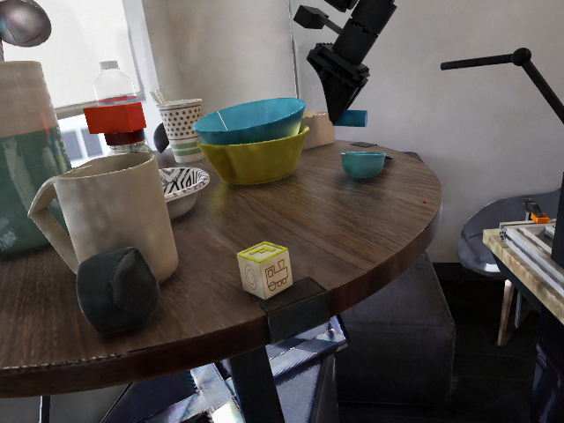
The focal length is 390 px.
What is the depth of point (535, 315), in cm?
179.1
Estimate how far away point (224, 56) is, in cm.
192.1
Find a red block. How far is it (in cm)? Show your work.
Pixel: (124, 117)
Endpoints: (86, 121), (144, 116)
Span in the image = sqrt((144 - 86)^2 + (121 - 116)^2) = 58 px
Real span ≈ 6.5 cm
Depth = focal length * real span / span in the image = 390 * 6.5 / 58 = 43.7 cm
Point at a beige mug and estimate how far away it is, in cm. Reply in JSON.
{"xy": [99, 205], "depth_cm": 28.7}
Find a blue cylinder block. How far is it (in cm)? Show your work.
Pixel: (361, 116)
Endpoints: (338, 118), (367, 118)
Span in the image = 367 - 338 = 29 px
Real span ≈ 5.1 cm
Depth = focal length * real span / span in the image = 390 * 5.1 / 29 = 68.6 cm
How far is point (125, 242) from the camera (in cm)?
30.1
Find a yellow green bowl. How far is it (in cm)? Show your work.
Pixel: (272, 159)
Endpoints: (209, 163), (301, 151)
Span in the image = sqrt((301 - 209)^2 + (163 - 151)^2) = 93 px
Real span ≈ 13.6 cm
Depth = focal length * real span / span in the image = 390 * 13.6 / 93 = 57.0 cm
